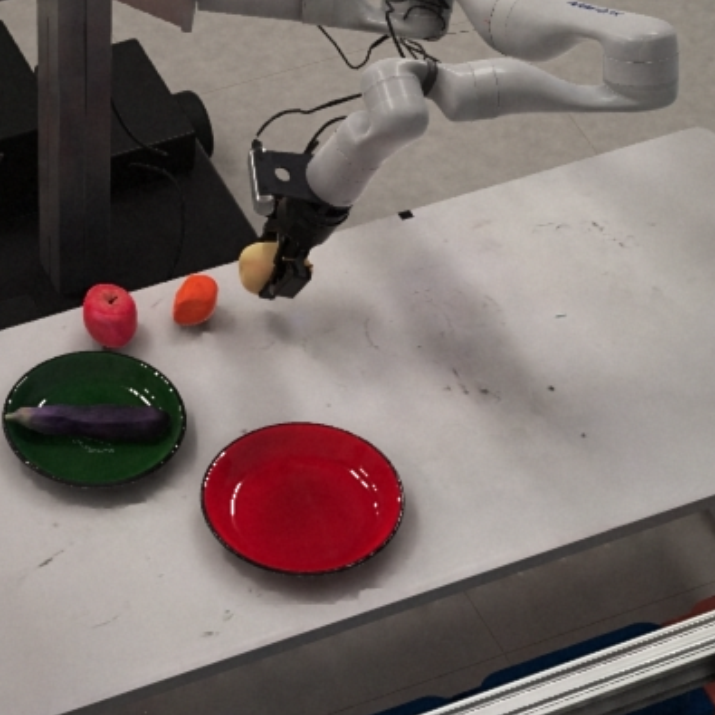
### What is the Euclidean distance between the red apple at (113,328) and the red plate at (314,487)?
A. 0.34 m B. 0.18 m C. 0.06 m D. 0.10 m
A

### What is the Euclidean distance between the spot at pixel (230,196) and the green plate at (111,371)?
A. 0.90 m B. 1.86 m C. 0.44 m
A

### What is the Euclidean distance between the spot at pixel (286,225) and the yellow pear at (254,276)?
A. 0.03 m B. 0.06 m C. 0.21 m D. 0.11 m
D

